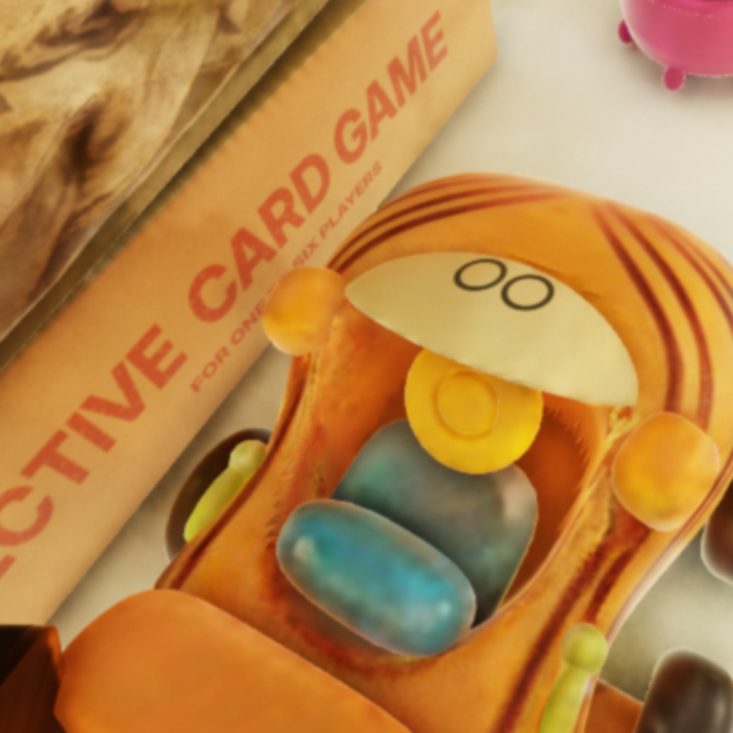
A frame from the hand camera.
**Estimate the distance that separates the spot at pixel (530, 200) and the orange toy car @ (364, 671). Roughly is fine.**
3 inches

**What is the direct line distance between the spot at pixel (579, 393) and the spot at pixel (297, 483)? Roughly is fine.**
2 inches

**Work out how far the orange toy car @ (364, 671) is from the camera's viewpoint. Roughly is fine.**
4 inches

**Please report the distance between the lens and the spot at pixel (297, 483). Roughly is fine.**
5 inches

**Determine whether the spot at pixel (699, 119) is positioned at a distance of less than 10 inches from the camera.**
Yes

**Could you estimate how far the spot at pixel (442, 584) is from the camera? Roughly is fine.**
4 inches

